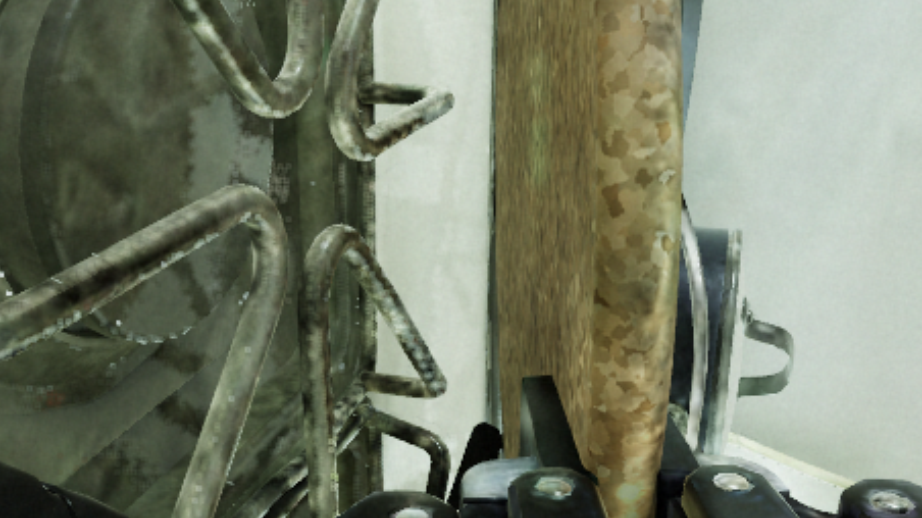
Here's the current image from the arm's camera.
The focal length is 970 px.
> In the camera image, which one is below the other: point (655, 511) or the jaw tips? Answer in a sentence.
Point (655, 511) appears below the jaw tips in the camera image.
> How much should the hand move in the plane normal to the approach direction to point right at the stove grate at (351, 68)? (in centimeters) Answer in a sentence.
The alignment correction needed for the stove grate at (351, 68) in the tool frame is 4.1 cm to the left and 5.6 cm up.
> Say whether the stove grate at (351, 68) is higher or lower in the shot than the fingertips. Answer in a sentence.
The stove grate at (351, 68) is higher in the shot.
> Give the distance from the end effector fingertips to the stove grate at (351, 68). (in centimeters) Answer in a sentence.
The distance separating the stove grate at (351, 68) from the fingertips is 10.0 cm.
